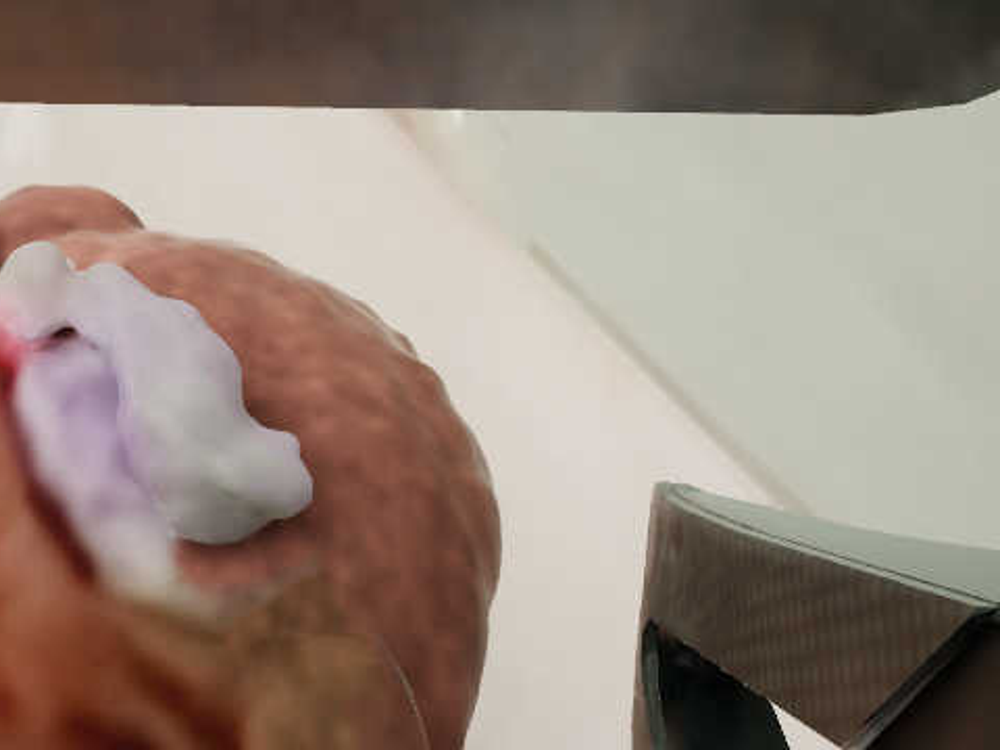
[request] how much to move the arm left or right and up or down so it lines up with pixel 448,482
(in cm) No need to be exact.
[reply] 2 centimetres to the right / 0 centimetres up.
[request] left or right of the jaws: pixel 911,226
[reply] Right.
[request] Tell me the distance from the viewpoint to pixel 911,226. (in cm) No need to be exact.
[reply] 28 centimetres.
[request] fingertips—pixel 919,461 distance in cm? No need to be exact.
[reply] 22 centimetres.
[request] So how far away from us is pixel 448,482 in this picture in cm? No need to be exact.
[reply] 13 centimetres.
